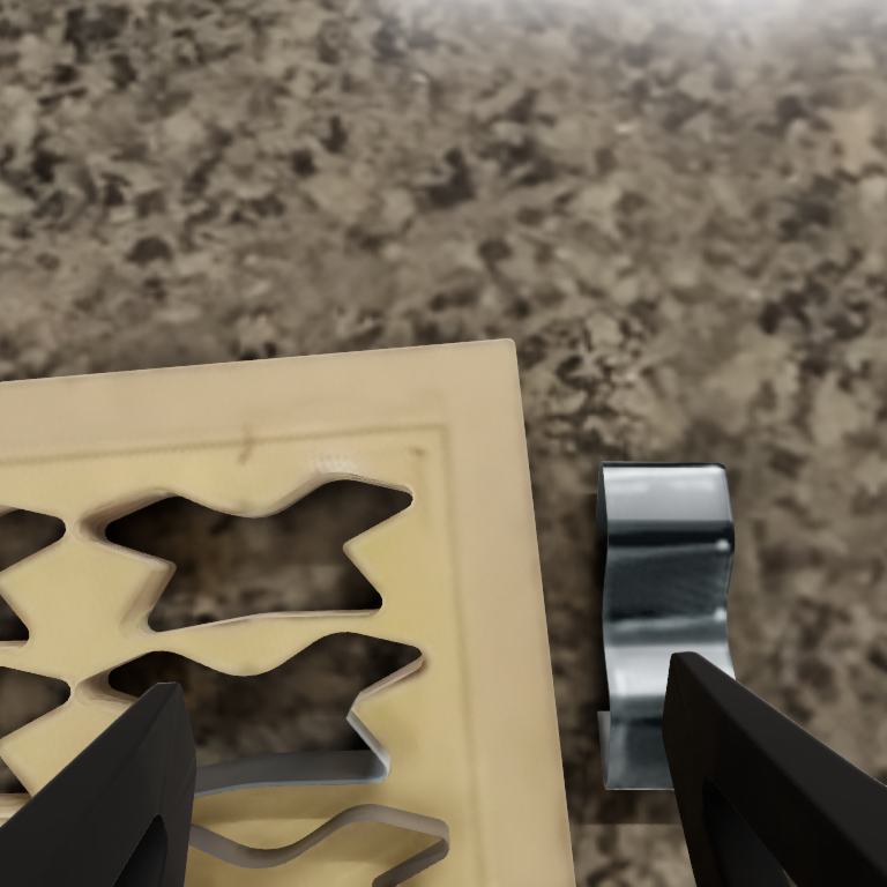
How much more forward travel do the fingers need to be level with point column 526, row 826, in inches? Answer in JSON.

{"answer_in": 0.8}

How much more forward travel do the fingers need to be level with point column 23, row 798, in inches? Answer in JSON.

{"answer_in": 1.4}

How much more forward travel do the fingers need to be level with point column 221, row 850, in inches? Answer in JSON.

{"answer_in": 0.7}

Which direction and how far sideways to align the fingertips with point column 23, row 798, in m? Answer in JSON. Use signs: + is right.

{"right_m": -0.074}

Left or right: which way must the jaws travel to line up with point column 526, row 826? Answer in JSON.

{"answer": "right"}

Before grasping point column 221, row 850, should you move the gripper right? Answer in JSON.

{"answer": false}

